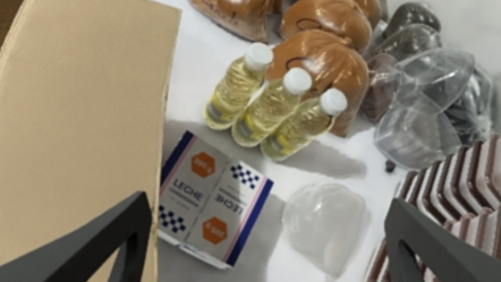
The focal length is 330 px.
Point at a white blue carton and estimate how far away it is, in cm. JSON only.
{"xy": [239, 208], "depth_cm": 36.5}
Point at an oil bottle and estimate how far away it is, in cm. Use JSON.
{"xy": [259, 110], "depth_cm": 40.4}
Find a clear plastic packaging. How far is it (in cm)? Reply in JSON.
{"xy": [453, 97], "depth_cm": 56.2}
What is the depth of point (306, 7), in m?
0.535
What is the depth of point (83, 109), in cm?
20.2
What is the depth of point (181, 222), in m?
0.332
